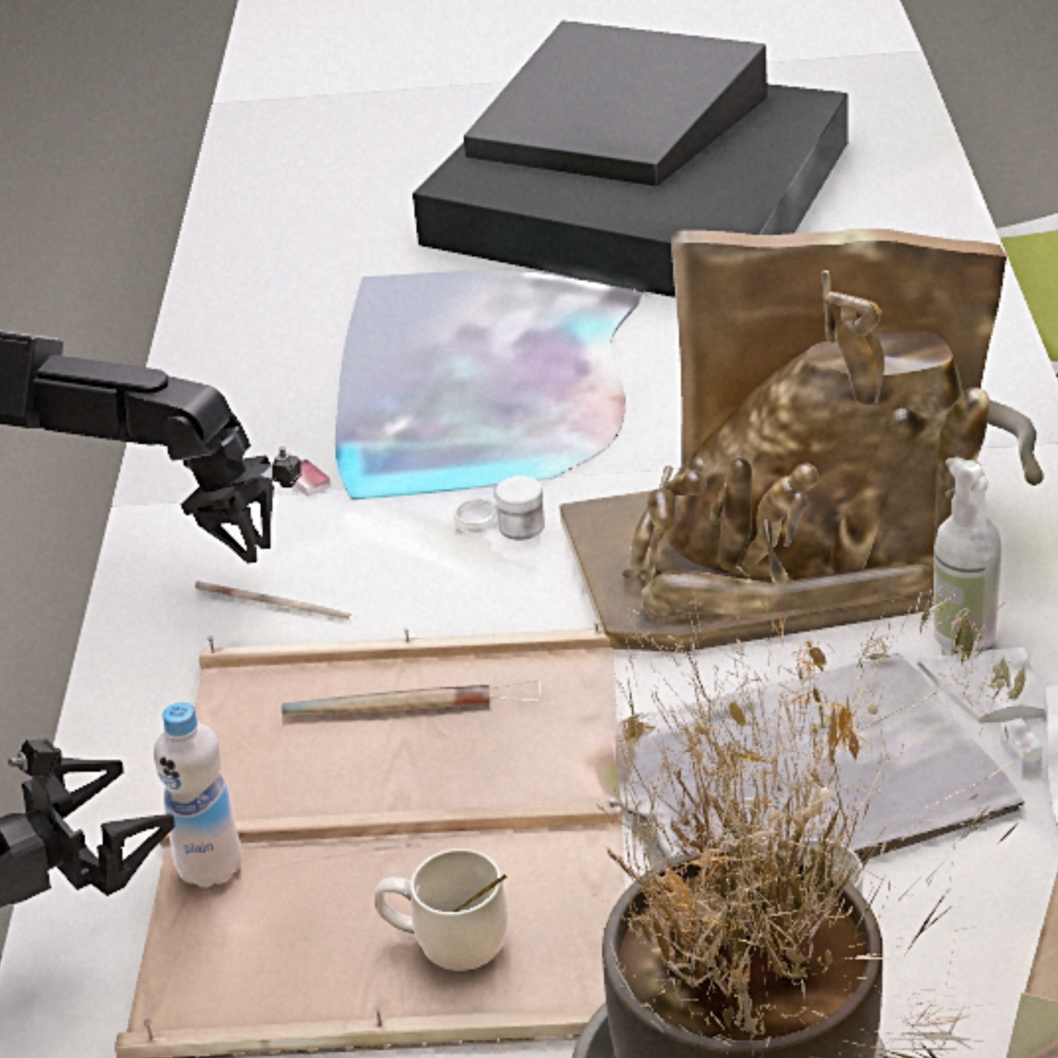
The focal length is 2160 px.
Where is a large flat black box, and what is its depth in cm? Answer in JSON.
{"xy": [482, 216], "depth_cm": 314.8}
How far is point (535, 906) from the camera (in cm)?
207.0
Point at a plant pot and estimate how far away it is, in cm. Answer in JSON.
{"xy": [756, 954], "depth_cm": 175.0}
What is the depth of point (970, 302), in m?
2.430
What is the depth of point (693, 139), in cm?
321.5
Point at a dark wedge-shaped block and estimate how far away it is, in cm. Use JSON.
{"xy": [599, 113], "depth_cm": 326.0}
